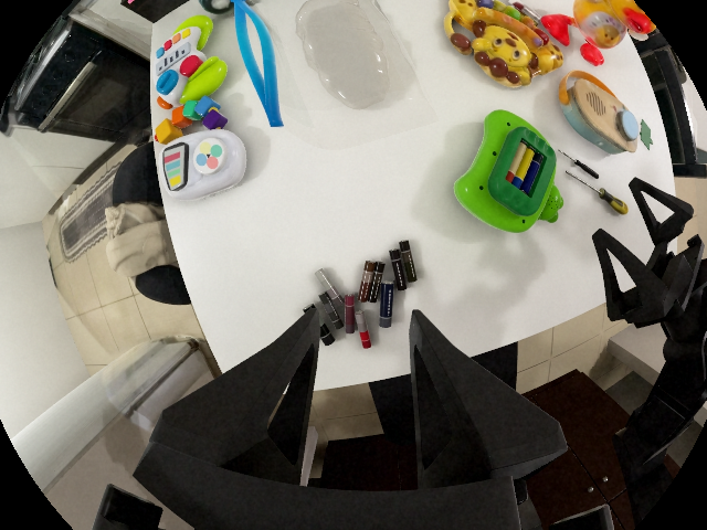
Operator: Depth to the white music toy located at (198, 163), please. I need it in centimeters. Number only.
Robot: 23.0
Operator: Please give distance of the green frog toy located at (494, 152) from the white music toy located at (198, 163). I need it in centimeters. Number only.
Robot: 29.4
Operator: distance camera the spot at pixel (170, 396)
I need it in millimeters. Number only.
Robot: 855
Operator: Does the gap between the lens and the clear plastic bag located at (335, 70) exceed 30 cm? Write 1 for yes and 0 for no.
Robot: 0
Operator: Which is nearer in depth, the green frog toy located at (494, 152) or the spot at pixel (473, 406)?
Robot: spot at pixel (473, 406)
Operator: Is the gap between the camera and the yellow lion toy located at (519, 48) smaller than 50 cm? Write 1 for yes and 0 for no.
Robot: 1
